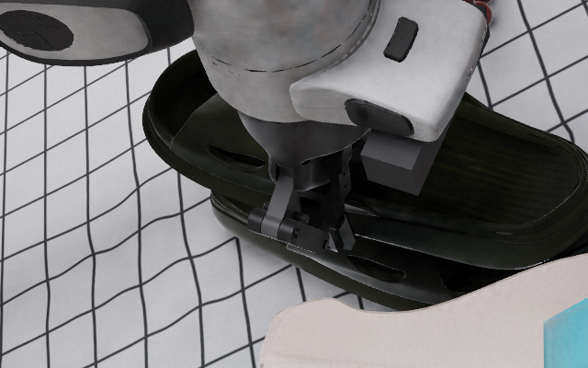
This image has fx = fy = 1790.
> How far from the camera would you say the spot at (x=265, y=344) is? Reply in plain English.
I'd say 35.9 inches.
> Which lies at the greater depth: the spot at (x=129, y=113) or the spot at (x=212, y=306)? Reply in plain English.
I'd go with the spot at (x=129, y=113).
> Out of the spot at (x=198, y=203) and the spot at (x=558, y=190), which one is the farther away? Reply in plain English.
The spot at (x=198, y=203) is further.
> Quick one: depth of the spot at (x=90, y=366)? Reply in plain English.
Looks like 45.2 inches.
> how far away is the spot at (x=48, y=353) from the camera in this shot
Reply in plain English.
Close to 46.5 inches.
